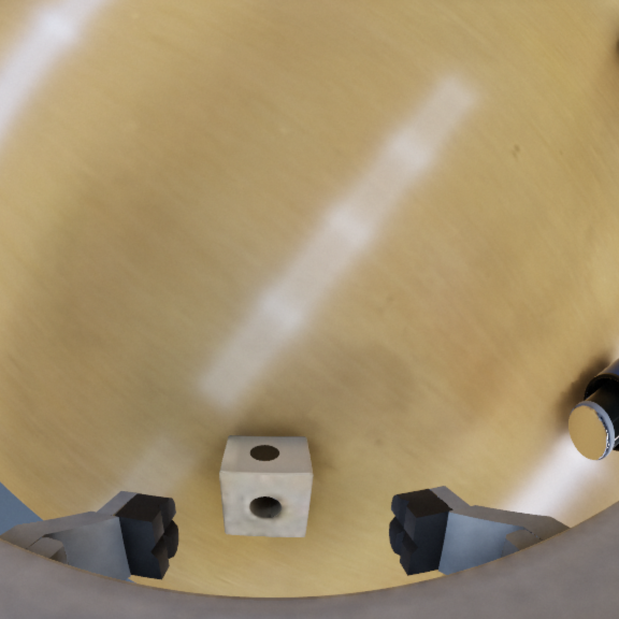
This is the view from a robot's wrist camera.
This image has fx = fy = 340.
- left/right shift for the white block (inches): left: 0.4
- pixel column 475, row 276 sideways correction (inches): right: 2.9
- pixel column 316, row 261 sideways correction (inches): right: 0.4
- three-part TCP move to pixel column 44, row 354 (inches): left: 3.9; up: 1.7; forward: 1.3
